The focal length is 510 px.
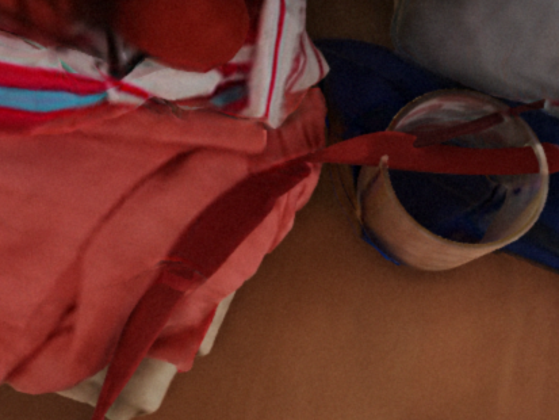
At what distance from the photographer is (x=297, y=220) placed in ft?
0.895

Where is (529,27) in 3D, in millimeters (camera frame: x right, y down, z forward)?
(117, -85, 234)

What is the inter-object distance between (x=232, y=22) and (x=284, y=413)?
0.166 m

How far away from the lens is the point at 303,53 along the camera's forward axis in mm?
230

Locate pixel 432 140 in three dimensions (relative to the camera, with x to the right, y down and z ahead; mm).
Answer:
(71, -33, 235)

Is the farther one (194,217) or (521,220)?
(521,220)

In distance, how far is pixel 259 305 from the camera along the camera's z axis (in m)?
0.248

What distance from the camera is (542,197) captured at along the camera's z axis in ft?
0.755

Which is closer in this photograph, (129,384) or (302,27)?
(129,384)

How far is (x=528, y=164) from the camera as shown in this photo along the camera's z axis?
0.239m

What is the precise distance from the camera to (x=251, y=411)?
0.742 feet

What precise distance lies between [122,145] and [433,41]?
0.595ft

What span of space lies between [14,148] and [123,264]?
5.5cm

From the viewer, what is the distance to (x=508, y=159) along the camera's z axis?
242 millimetres

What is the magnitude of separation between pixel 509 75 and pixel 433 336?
0.138 m

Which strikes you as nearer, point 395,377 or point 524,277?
point 395,377

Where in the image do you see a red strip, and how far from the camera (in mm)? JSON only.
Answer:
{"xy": [473, 160], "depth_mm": 245}

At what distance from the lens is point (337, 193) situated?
27.7 centimetres
